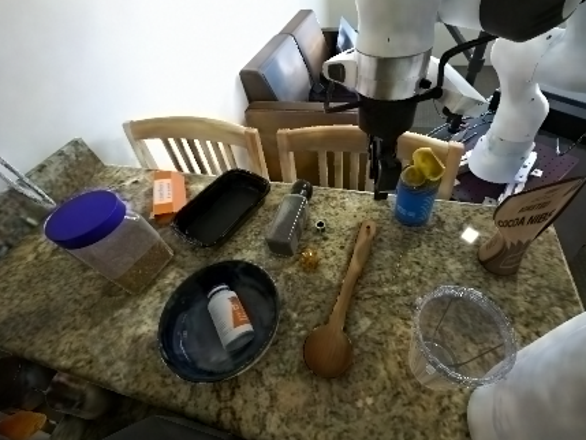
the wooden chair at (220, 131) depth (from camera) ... 0.809 meters
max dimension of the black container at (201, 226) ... 0.224 meters
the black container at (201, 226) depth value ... 0.636 meters
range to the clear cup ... 0.409 meters
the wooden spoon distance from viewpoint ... 0.434 meters
